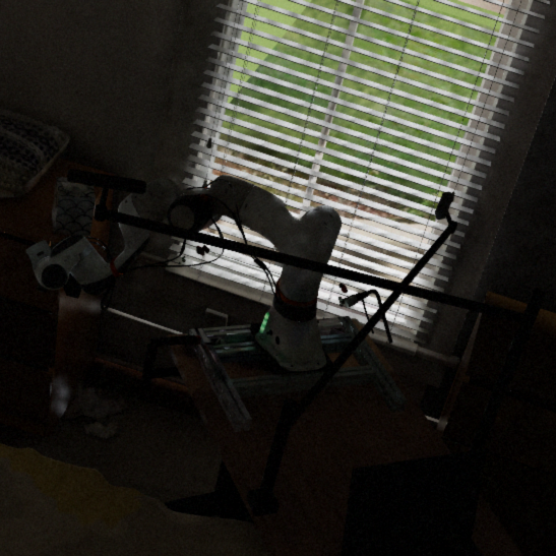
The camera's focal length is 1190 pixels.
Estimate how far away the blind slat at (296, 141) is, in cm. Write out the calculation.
True size ~ 91.2 cm
Edges: (197, 109), (477, 200)
Apparent size = sqrt((477 - 197)**2 + (200 - 109)**2) = 294 px
Distance from the camera = focal length * true size / apparent size = 1190 * 91.2 / 294 = 369.1 cm
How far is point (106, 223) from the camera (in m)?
4.014
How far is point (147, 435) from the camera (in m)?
4.134
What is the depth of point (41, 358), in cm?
381.8
